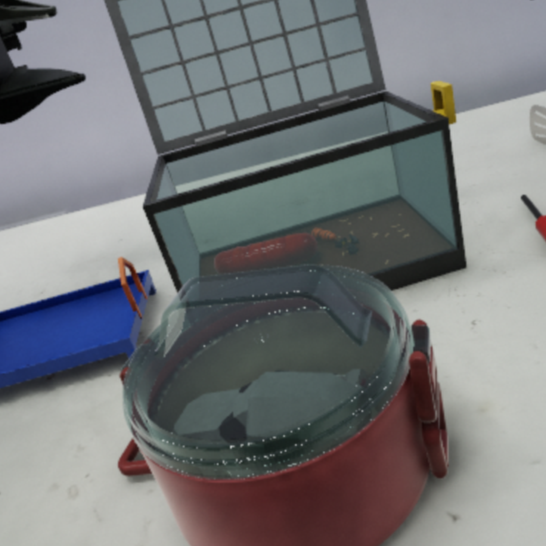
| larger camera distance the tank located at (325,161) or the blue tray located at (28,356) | the blue tray |
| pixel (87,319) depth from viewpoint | 49 cm |
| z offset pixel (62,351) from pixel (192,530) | 20 cm |
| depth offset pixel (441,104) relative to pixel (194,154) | -11 cm |
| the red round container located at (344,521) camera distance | 23 cm |
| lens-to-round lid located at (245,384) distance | 24 cm |
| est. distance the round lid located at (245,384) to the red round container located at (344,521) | 7 cm |
